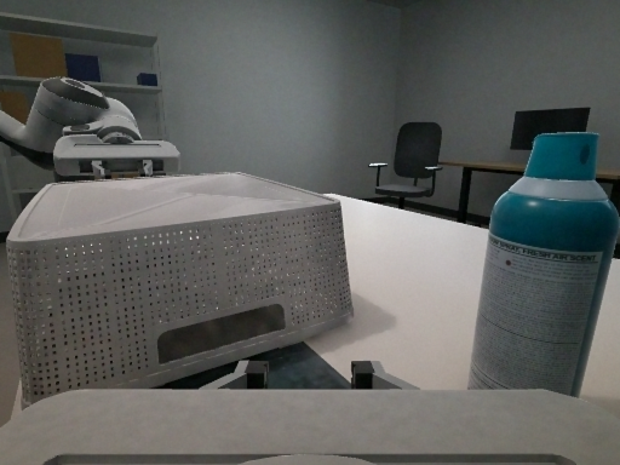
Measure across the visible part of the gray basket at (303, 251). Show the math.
Actual size ≈ 26.3 cm
Edges: (12, 299), (346, 258)
Size in pixels = √((346 - 12)² + (299 - 258)²) = 337 px
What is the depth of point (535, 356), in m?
0.210
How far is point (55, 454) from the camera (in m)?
0.100
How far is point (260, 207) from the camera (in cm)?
33.5
